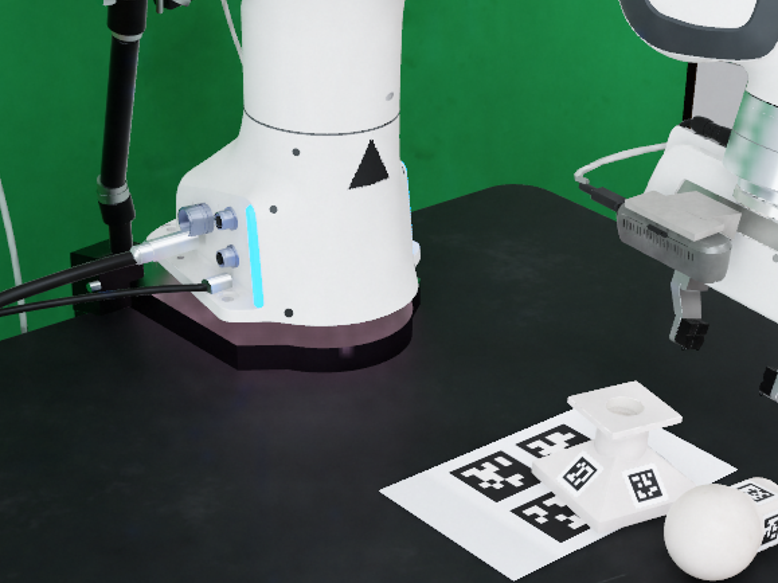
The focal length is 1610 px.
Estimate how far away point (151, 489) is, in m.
1.037
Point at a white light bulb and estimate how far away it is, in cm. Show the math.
Location: (745, 515)
Endpoints: (707, 483), (758, 552)
Size in pixels = sqrt((758 - 707)^2 + (552 - 483)^2) = 86 px
True size: about 5.1 cm
Depth = focal length * true size / size in pixels = 1610 * 5.1 / 86 = 95.5 cm
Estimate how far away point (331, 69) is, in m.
1.086
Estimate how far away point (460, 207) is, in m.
1.487
